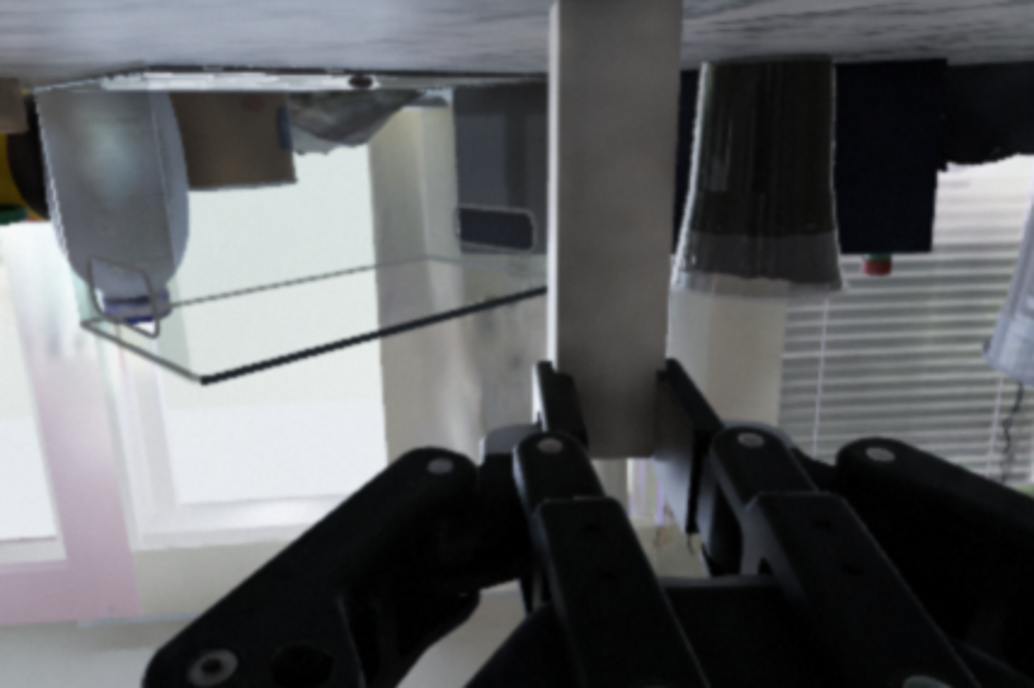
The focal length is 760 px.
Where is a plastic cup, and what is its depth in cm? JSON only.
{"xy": [737, 182], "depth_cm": 38.6}
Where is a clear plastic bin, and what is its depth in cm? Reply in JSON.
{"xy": [207, 202], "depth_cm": 29.8}
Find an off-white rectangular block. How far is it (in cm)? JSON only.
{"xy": [630, 231], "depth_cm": 15.2}
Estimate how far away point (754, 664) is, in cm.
8.3
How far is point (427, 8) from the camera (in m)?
0.18
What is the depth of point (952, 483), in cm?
11.2
